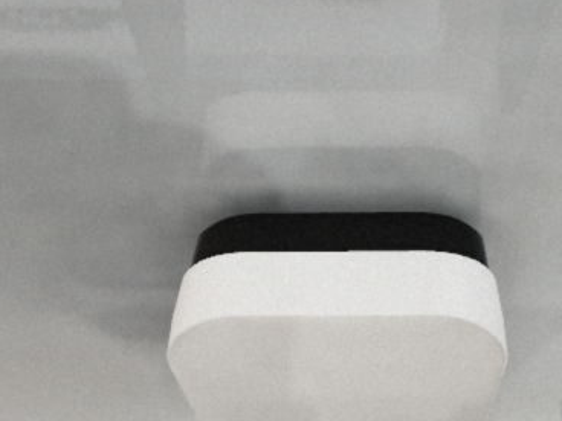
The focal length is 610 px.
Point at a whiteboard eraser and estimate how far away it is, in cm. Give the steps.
Position in the image: (411, 316)
Opposite edges: (167, 344), (505, 344)
Span in pixels = 505 − 167 = 338 px
Physical span ≈ 5.7 cm
Distance = focal length × physical span / span in pixels = 610 × 5.7 / 338 = 10.3 cm
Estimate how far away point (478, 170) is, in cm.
10.4
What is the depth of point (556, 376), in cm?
19.8
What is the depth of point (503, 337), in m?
0.103
